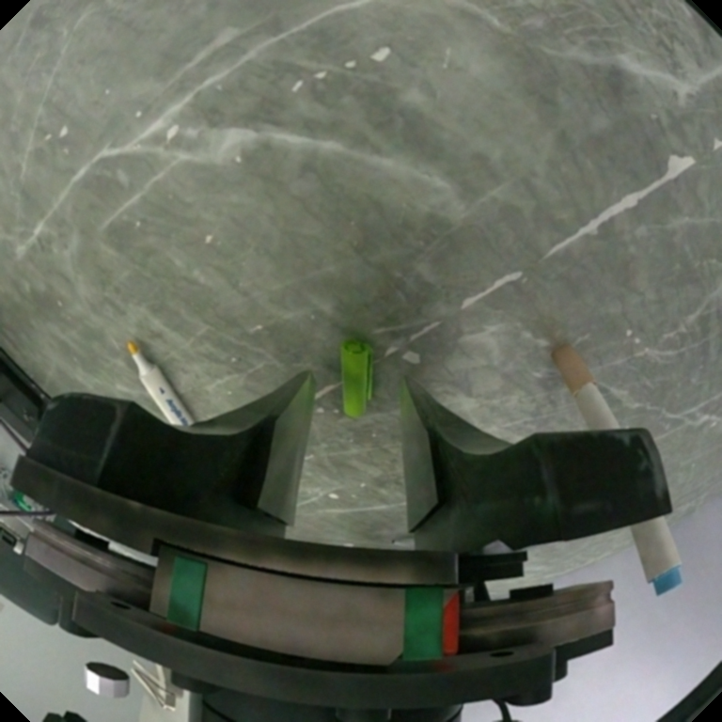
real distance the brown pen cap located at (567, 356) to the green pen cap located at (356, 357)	0.10 meters
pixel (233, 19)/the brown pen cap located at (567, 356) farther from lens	the brown pen cap located at (567, 356)
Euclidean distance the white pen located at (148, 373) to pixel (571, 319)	0.22 meters
